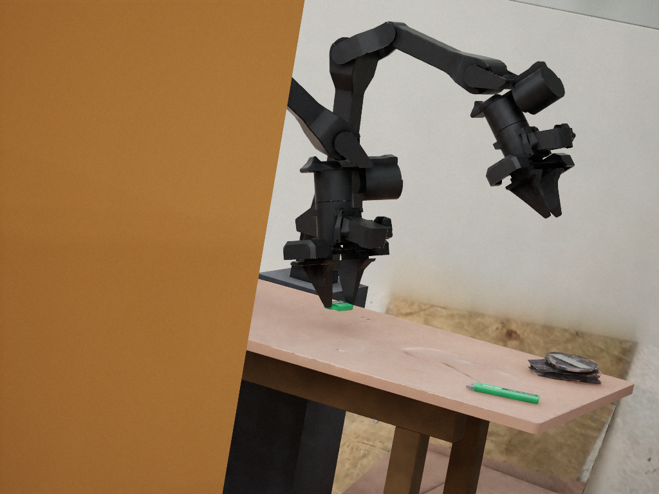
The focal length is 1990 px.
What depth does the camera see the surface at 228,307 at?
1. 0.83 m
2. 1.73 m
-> 2
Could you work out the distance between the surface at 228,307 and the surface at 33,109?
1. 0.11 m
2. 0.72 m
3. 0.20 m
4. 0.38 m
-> 4
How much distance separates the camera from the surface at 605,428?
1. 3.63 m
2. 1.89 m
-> 1
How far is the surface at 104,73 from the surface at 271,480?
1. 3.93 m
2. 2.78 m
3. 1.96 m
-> 3
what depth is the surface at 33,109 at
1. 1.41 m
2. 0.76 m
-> 1
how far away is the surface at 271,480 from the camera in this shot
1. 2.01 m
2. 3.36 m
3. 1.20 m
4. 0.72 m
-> 2
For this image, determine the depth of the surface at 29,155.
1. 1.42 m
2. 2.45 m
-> 1
